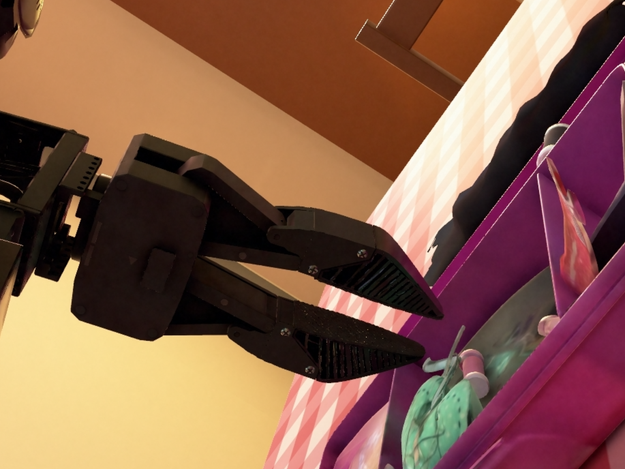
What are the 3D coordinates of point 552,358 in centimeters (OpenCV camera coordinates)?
(8.9, 4.6, 37.2)

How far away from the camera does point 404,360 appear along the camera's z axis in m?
0.504

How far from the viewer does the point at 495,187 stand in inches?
29.79

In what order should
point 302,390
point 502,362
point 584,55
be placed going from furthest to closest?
1. point 302,390
2. point 584,55
3. point 502,362

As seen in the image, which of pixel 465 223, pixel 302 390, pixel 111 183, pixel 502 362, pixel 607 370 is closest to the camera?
pixel 607 370

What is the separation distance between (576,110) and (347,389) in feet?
1.097

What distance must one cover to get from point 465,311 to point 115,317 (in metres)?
0.197

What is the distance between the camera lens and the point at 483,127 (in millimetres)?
1014

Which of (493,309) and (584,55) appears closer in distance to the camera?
(493,309)

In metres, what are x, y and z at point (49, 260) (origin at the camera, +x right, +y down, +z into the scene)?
(-0.120, 0.012, 0.462)

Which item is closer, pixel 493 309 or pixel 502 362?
pixel 502 362

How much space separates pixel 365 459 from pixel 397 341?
2.81 inches

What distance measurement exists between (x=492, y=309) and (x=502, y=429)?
17.3 cm

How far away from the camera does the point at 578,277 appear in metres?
0.392

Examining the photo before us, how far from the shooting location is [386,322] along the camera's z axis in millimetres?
896

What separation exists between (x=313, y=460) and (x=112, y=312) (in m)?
0.418

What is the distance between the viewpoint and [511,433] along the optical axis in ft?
1.278

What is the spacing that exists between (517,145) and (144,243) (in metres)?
0.376

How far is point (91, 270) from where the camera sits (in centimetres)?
46.1

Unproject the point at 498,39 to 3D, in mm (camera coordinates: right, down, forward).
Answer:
(234, -245, 1265)

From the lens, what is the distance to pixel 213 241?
0.470 metres

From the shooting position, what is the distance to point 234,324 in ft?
1.613

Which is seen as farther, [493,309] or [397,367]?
[493,309]
